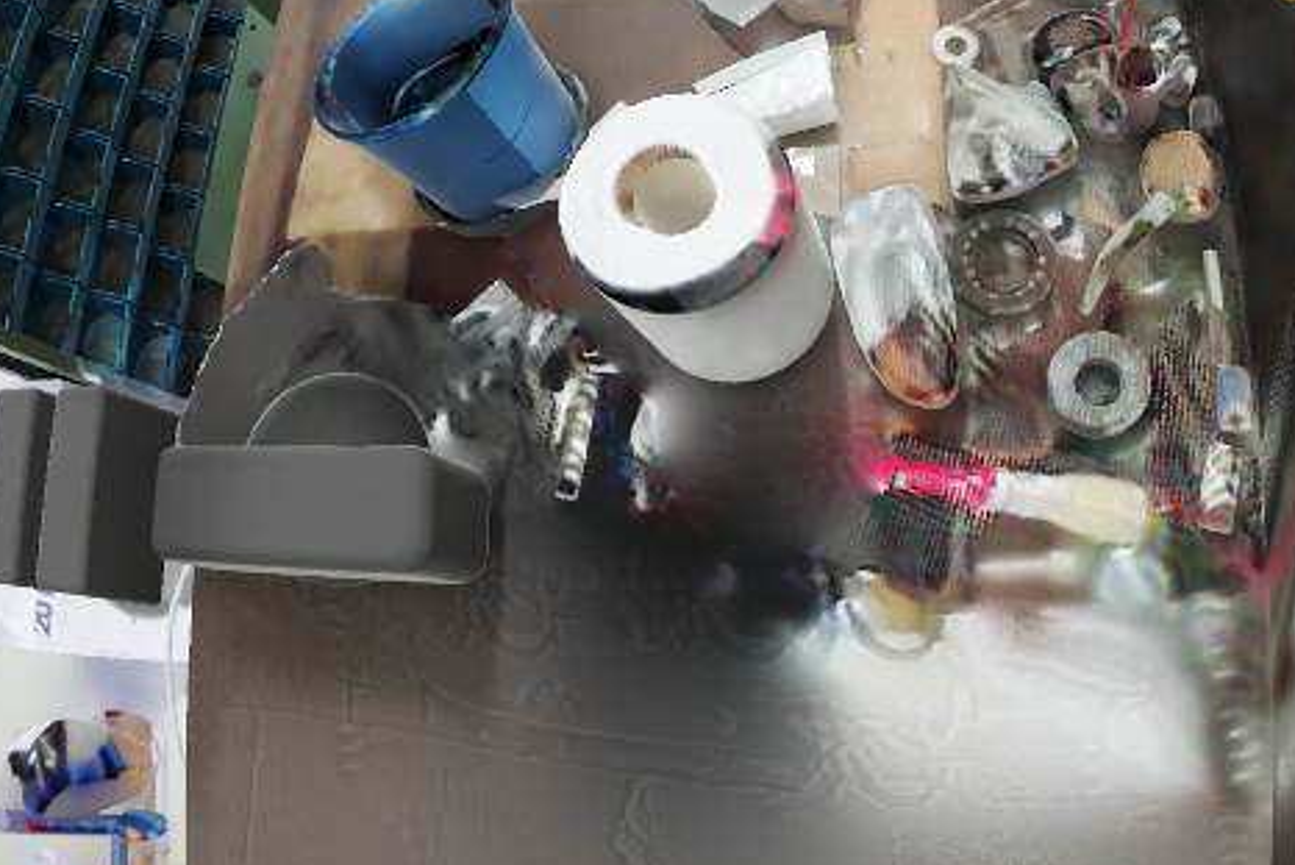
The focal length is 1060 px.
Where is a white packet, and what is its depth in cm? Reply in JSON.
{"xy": [798, 84], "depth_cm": 54.7}
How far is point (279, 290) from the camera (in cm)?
59.3
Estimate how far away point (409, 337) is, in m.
0.56
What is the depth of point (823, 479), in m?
0.50
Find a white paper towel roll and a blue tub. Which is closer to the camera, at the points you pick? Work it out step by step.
White paper towel roll: pixel (696, 218), depth ≈ 50.1 cm
Blue tub: pixel (382, 84), depth ≈ 56.4 cm
Comparison: 50.1 < 56.4
Closer: white paper towel roll
